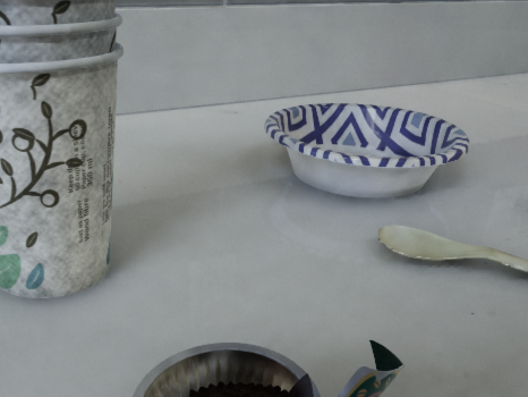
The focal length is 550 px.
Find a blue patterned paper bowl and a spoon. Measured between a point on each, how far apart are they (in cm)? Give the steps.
Blue patterned paper bowl: pixel (402, 163), depth ≈ 35.6 cm
Spoon: pixel (397, 238), depth ≈ 33.0 cm
Gap across the image ≈ 5.0 cm
Depth gap = 35.6 - 33.0 = 2.6 cm
Total distance = √(gap across the image² + depth gap²) = √(5.0² + 2.6²) = 5.6 cm
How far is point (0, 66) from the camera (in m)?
0.207
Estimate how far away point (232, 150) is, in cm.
48.7
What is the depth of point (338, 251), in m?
0.324
